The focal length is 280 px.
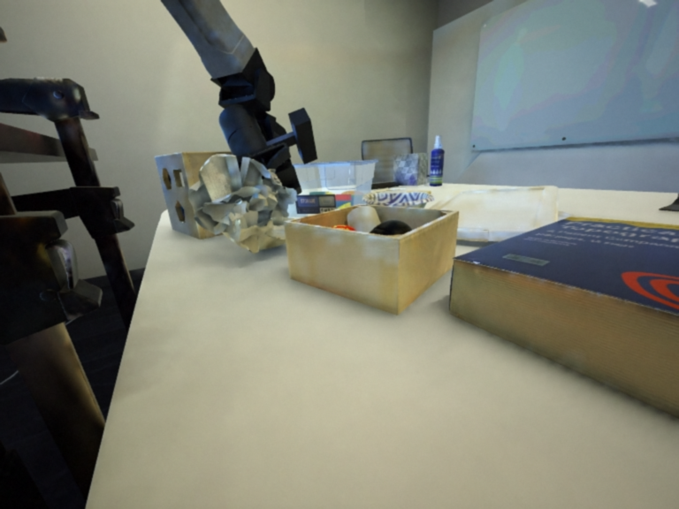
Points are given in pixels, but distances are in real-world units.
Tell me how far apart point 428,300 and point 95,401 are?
0.745 ft

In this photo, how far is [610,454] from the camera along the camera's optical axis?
11.5 centimetres

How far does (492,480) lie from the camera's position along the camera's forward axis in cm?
10.8

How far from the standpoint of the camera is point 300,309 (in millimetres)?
240

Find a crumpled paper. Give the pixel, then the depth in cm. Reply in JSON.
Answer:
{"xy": [253, 199], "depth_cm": 34.0}

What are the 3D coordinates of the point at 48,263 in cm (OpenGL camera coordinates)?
(-11.4, -0.4, -10.9)

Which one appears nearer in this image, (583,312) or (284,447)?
(284,447)

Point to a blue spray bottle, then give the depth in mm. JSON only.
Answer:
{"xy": [438, 163], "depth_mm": 1106}

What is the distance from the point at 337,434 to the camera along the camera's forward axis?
0.129 metres

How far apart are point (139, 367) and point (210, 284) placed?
0.126 m

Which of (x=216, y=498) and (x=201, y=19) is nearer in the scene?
(x=216, y=498)

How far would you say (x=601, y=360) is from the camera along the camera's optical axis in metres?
0.147

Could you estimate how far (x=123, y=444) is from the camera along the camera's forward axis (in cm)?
13.0

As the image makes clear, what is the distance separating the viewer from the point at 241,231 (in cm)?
31.5

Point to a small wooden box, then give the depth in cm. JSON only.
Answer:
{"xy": [405, 266], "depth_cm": 21.8}

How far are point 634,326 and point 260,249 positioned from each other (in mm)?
381

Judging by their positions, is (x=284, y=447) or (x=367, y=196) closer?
(x=284, y=447)

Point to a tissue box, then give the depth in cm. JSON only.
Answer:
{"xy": [404, 165], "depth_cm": 119.6}

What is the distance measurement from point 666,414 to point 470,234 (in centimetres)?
27.2

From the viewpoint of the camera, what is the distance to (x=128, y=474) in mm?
117

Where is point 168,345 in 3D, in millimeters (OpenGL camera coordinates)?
(-122, -65, -200)
